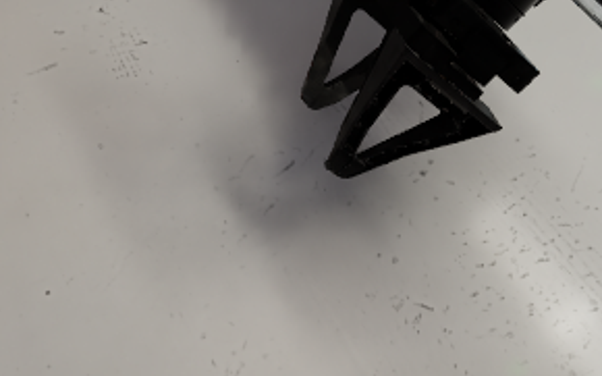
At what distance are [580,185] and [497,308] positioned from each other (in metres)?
0.09

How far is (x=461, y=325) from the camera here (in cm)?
40.4

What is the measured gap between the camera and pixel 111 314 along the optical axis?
42.1cm

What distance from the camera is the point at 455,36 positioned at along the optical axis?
0.33 metres

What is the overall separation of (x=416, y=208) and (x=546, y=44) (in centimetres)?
15.1

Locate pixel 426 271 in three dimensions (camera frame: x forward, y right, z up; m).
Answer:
(0.422, 0.069, -0.046)

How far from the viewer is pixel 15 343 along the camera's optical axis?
1.363ft

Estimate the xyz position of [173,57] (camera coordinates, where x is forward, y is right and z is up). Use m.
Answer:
(0.521, -0.087, 0.088)

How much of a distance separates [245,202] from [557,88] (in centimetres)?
20.7

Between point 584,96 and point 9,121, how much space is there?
1.209 ft

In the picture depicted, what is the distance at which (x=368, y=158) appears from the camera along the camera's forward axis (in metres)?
0.38

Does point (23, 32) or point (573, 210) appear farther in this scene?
point (23, 32)

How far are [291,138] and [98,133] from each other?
126 millimetres

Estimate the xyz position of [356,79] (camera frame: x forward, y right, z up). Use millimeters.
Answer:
(434, 31, 60)

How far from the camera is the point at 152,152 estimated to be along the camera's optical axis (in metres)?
0.48

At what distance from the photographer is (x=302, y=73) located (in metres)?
0.51

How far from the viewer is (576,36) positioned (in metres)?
0.51

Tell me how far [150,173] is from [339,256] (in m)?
0.13

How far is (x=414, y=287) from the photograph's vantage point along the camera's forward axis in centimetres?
41.7
